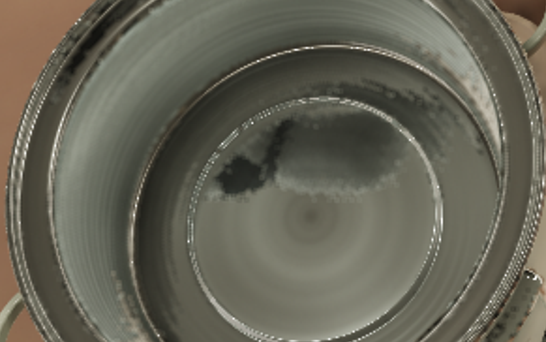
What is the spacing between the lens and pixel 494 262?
1.537 feet

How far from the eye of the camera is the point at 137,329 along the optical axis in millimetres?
573

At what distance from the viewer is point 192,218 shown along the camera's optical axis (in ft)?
1.976

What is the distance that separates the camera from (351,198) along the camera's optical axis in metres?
0.581

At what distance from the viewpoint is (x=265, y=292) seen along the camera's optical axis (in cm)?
57.8

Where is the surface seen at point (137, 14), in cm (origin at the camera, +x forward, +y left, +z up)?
(55.4, 6.4, 7.4)

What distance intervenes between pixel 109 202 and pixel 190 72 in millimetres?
80

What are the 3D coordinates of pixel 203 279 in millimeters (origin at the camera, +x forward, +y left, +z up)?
(590, 35, -54)

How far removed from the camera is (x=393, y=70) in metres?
0.601

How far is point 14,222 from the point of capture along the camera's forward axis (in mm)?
529

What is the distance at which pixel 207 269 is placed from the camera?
0.591 metres

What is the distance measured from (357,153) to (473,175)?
0.198 feet

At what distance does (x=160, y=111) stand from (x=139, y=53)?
2.04 inches
